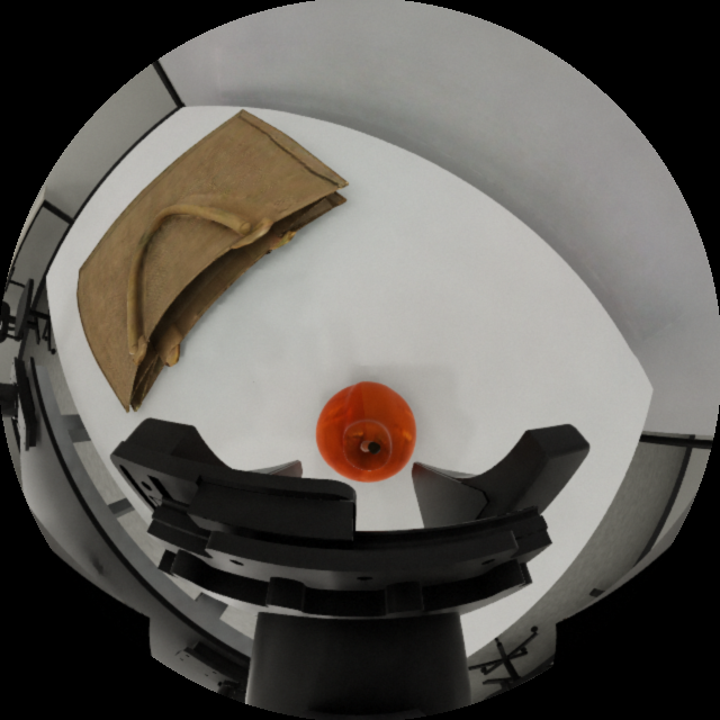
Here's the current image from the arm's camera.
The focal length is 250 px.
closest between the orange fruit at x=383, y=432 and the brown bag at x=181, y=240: the orange fruit
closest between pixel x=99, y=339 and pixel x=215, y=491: pixel x=215, y=491
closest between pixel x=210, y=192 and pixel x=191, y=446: pixel x=191, y=446
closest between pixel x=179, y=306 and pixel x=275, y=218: pixel x=275, y=218
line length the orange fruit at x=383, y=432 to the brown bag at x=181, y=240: 28.1 centimeters
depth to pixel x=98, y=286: 20.2 centimeters
